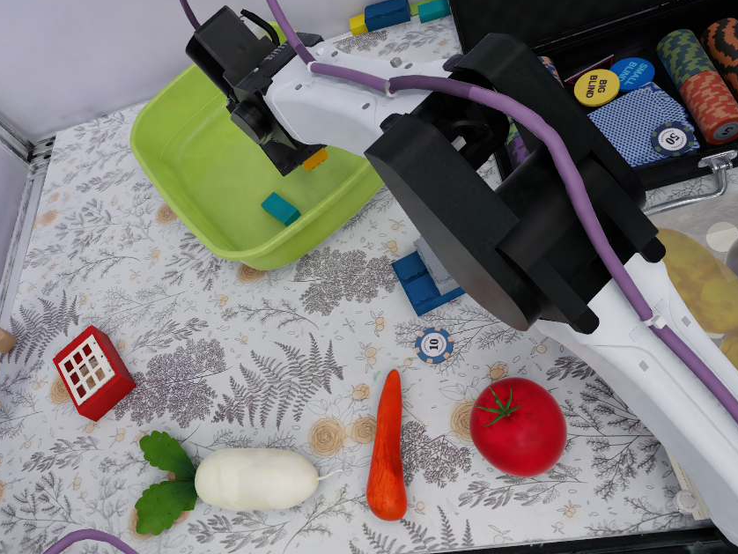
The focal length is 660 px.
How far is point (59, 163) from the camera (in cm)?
107.8
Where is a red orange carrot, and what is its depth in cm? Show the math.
Pixel: (383, 476)
Edge pixels: (381, 394), (387, 521)
Apparent size = sqrt((387 - 381)^2 + (521 - 394)^2) = 127 px
True size ≈ 11.8 cm
Distance = focal length * true size / apparent size = 660 * 11.8 / 127 = 61.3 cm
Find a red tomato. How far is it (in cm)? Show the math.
Pixel: (513, 406)
Edge pixels: (486, 460), (552, 394)
Apparent size = sqrt((552 - 486)^2 + (460 - 394)^2) = 93 px
True size ≈ 7.9 cm
Distance = focal length * true size / apparent size = 660 * 7.9 / 93 = 56.1 cm
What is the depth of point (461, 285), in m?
0.371
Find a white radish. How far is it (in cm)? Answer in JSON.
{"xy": [217, 483], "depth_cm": 62.8}
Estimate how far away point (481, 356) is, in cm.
65.7
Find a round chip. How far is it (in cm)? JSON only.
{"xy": [677, 143], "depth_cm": 67.3}
